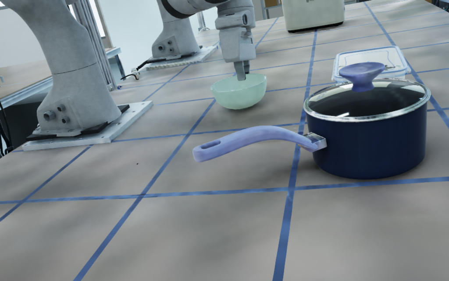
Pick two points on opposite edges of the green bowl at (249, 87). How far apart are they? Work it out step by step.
Real size ≈ 12.1 cm
Opposite edges: (213, 96), (266, 87)
Apparent size = √((266 - 213)² + (96 - 87)²) = 54 px
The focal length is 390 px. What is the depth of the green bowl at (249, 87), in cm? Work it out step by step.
Distance = focal length × real size / apparent size = 390 × 12.1 / 54 = 87.4 cm
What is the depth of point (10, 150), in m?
1.707
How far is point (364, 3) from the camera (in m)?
2.092
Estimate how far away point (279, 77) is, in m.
1.099
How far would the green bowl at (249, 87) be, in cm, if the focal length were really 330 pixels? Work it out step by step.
Distance = focal length × real size / apparent size = 330 × 12.1 / 54 = 73.9 cm
